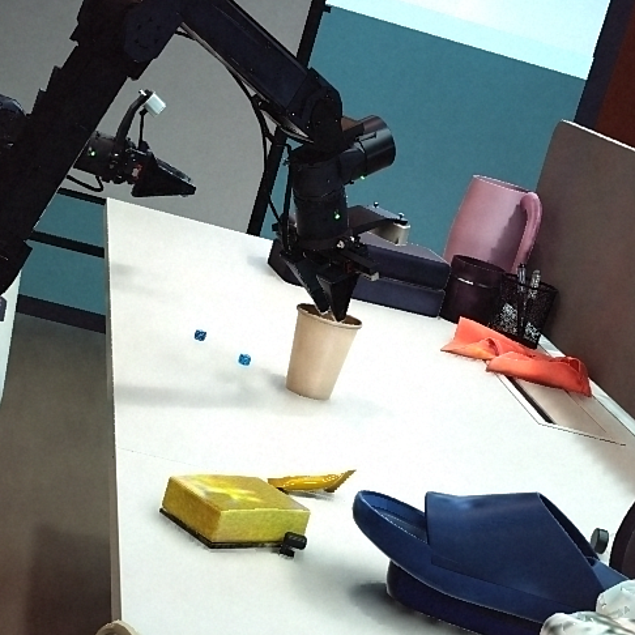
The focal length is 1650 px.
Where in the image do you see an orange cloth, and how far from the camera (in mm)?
(531, 362), 2310 mm

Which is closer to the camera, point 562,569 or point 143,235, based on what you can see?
point 562,569

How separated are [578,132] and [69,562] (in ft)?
4.279

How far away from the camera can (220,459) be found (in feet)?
5.025

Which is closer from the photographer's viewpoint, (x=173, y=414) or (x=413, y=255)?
(x=173, y=414)

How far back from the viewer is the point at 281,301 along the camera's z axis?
236.8 centimetres

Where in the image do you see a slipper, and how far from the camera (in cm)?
(521, 566), 123.5 cm

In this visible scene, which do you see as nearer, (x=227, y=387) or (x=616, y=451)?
(x=227, y=387)

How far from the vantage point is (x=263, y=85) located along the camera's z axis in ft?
5.503

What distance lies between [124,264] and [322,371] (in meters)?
0.547

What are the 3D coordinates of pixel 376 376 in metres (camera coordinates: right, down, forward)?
(0.074, 0.074, 2.063)

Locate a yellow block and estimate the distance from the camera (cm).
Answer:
(255,504), 131.2 cm

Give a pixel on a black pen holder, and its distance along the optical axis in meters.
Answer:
(510, 336), 2.544 meters

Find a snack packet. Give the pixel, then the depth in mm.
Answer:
[323,484], 1496 mm

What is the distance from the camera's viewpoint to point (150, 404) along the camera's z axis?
64.78 inches

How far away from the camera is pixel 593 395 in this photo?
234.9 centimetres

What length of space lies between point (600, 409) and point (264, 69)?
830mm

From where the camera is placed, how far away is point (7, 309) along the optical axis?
188.0 cm

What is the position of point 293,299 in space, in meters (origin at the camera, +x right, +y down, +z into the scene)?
(-0.035, -0.026, 2.403)

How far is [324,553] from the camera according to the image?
1.359m

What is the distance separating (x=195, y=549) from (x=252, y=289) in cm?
113.2

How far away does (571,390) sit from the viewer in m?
2.306

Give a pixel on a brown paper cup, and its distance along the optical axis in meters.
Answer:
[316, 344], 1.836 meters
